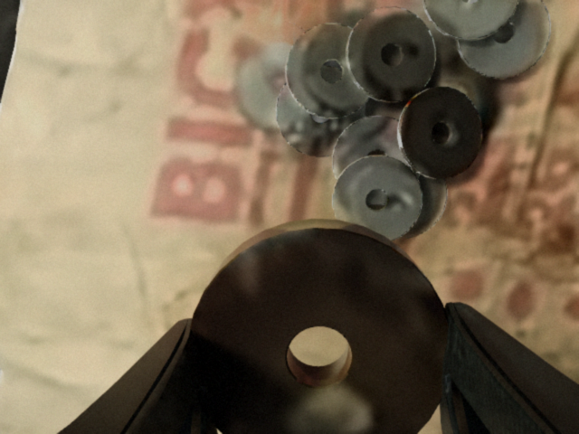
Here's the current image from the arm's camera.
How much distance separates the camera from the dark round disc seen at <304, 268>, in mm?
90 millimetres
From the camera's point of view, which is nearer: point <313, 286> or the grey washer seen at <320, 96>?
Point <313, 286>
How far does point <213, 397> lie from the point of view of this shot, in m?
0.095 metres
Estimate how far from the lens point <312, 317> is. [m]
0.091 metres
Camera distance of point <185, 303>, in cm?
18.1 centimetres
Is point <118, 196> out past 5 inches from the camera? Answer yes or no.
Yes
